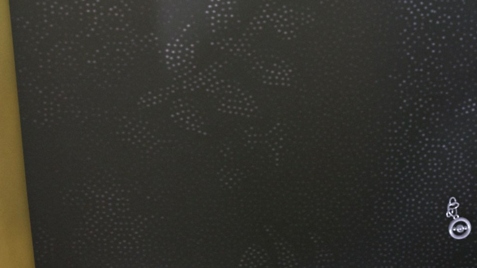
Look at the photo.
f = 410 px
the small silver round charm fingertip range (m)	0.172
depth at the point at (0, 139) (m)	0.189
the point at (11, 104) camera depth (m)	0.200
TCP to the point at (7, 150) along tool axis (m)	0.095
